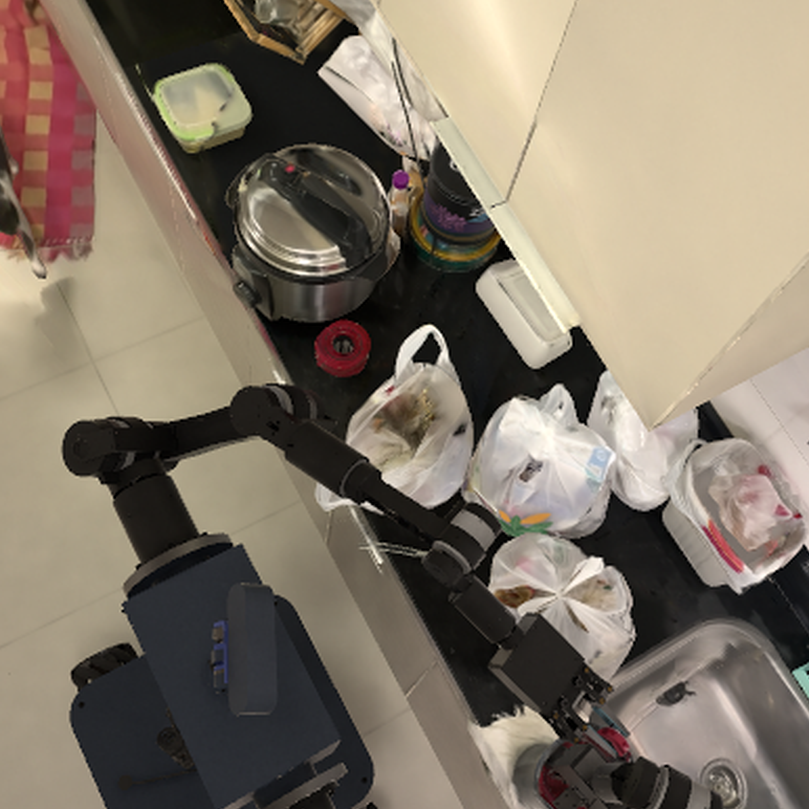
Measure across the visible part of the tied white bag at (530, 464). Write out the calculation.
Physical size ≈ 26.0 cm
Opposite edges: (493, 415), (585, 536)
Size in the image = √((585 - 493)² + (536 - 415)²) = 152 px
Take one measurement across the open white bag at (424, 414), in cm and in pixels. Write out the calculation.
Physical size ≈ 19.0 cm
Opposite edges: (382, 385), (472, 448)
Size in the image = √((472 - 382)² + (448 - 385)²) = 110 px
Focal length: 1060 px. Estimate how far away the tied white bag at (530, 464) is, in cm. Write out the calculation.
Distance = focal length · physical size / size in the image = 1060 · 26.0 / 152 = 181.3 cm
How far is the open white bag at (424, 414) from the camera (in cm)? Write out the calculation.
Distance = focal length · physical size / size in the image = 1060 · 19.0 / 110 = 183.1 cm
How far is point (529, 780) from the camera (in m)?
1.565
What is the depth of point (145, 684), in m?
2.176
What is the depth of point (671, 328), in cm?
121.4
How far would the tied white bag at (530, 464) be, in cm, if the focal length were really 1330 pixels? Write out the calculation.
Distance = focal length · physical size / size in the image = 1330 · 26.0 / 152 = 227.5 cm
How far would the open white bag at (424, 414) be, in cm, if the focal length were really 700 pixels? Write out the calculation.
Distance = focal length · physical size / size in the image = 700 · 19.0 / 110 = 120.9 cm
